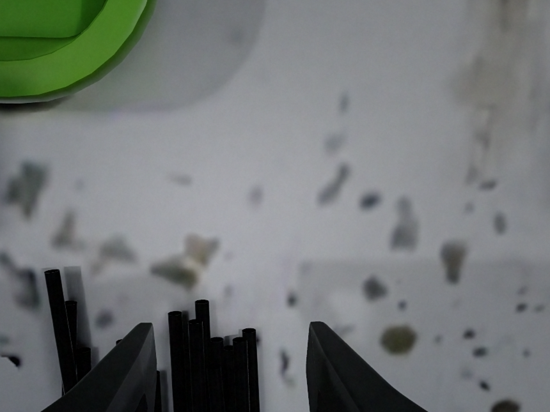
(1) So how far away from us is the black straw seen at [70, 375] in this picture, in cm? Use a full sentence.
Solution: From where the picture was taken, the black straw seen at [70, 375] is about 17 centimetres away.
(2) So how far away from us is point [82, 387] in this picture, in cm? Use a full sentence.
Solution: From where the picture was taken, point [82, 387] is about 8 centimetres away.
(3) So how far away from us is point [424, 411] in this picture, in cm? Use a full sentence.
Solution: From where the picture was taken, point [424, 411] is about 7 centimetres away.
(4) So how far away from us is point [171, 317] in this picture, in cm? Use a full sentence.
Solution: From where the picture was taken, point [171, 317] is about 17 centimetres away.
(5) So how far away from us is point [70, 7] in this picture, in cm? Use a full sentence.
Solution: From where the picture was taken, point [70, 7] is about 16 centimetres away.
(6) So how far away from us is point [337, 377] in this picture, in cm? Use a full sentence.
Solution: From where the picture was taken, point [337, 377] is about 9 centimetres away.
